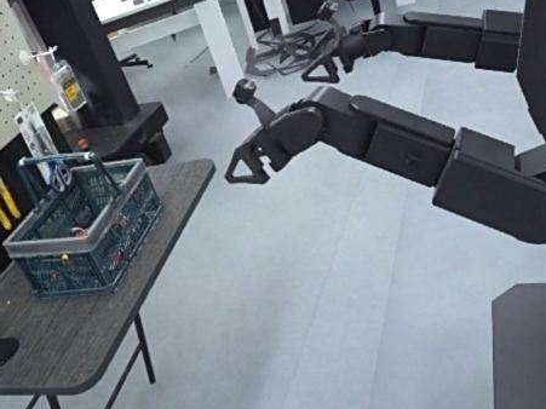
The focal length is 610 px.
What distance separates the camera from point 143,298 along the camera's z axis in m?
1.24

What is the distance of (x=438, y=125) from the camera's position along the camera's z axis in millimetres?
835

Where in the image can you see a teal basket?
(61, 288)

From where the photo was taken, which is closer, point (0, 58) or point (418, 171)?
point (418, 171)

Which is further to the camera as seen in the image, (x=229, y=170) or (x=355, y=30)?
(x=355, y=30)

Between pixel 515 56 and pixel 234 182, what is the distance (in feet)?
2.03

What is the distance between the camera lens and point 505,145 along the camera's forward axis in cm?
82.5

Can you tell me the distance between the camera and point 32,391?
1.10 m

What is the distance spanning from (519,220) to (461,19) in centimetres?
56.1

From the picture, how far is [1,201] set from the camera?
1450 mm

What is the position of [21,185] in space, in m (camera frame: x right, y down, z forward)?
(-0.621, -0.046, 1.512)

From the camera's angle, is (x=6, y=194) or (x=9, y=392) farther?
(x=6, y=194)

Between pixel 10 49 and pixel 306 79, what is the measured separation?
0.70m

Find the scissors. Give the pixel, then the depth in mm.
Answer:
(32,117), 1335 mm

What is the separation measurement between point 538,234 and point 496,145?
0.418ft

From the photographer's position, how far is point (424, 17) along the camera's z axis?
1199mm

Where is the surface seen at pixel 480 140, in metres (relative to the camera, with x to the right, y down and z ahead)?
(0.276, -0.085, 0.818)

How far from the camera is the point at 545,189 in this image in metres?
0.76

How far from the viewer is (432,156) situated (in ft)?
2.68
